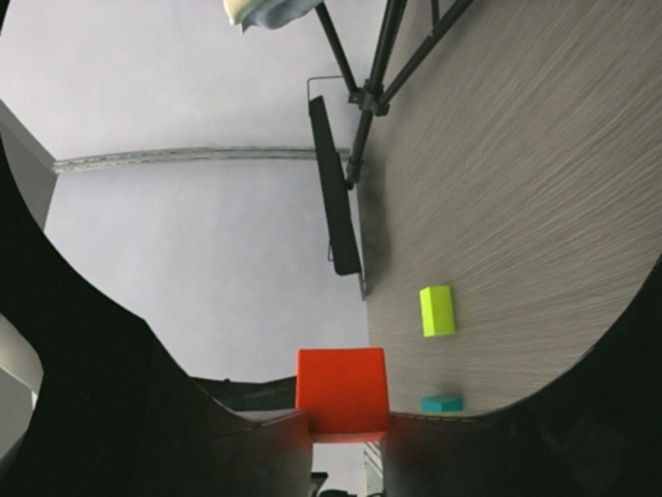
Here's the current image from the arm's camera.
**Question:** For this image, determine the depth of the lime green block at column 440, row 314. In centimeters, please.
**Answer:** 30.7 centimeters

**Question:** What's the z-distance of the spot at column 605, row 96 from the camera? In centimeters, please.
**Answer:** 11.7 centimeters

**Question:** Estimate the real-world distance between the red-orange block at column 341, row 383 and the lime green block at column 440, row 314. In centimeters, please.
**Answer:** 25.2 centimeters

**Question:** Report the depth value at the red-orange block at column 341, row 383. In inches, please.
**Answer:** 3.2 inches

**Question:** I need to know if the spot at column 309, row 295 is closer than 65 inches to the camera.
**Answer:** yes

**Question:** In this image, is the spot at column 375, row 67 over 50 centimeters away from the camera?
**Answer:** no

